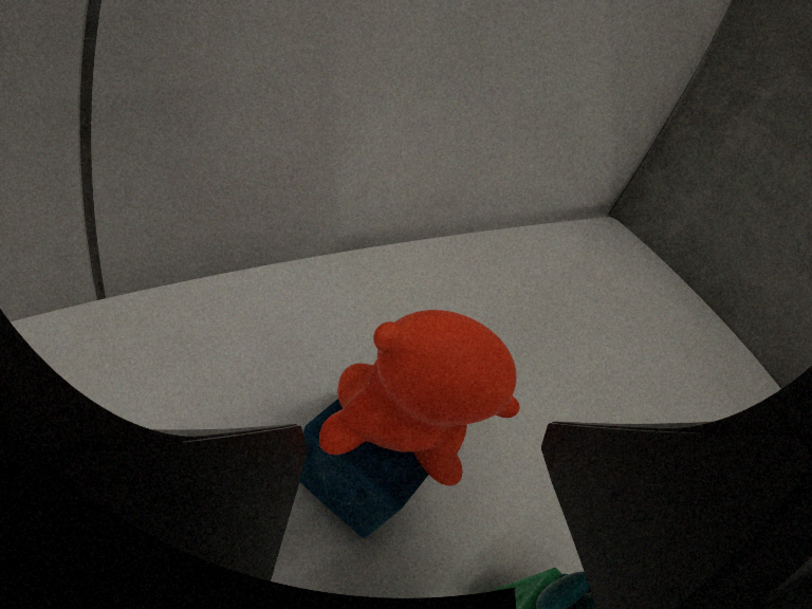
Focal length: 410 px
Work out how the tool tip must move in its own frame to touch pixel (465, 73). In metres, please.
In gripper coordinates, the offset from the fingertips to pixel (465, 73) is 0.041 m to the right, 0.114 m up and 0.254 m forward.

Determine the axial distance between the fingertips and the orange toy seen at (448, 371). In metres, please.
About 0.012 m along the axis.

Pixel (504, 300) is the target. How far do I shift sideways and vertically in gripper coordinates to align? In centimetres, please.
It's 9.1 cm to the right and 9.5 cm down in the gripper's frame.

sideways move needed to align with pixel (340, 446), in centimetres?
Looks like 3.2 cm to the left.

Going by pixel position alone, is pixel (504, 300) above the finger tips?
Yes.

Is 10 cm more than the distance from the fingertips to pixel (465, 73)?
No

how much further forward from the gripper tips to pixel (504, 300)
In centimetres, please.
Estimated 26.7 cm.

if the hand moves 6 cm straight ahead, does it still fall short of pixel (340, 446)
No

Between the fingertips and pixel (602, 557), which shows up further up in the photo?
In the photo, the fingertips appear further up.

